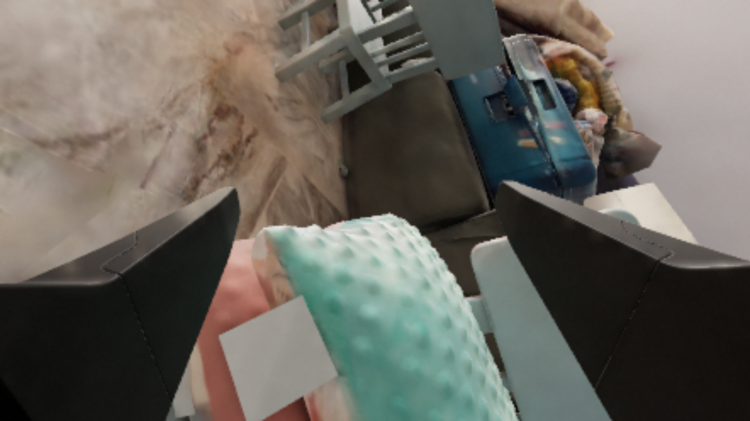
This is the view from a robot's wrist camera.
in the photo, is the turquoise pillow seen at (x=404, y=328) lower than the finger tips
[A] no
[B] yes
B

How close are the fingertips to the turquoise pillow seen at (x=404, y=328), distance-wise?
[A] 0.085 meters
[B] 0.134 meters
B

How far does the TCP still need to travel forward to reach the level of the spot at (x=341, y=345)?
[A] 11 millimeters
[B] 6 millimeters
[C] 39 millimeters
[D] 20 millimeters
C

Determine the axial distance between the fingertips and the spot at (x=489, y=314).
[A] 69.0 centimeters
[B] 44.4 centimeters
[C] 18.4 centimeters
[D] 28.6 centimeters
C

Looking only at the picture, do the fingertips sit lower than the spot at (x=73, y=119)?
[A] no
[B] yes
B

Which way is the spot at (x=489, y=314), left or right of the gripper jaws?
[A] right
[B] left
A

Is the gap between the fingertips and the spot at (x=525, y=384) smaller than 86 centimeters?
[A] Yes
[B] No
A

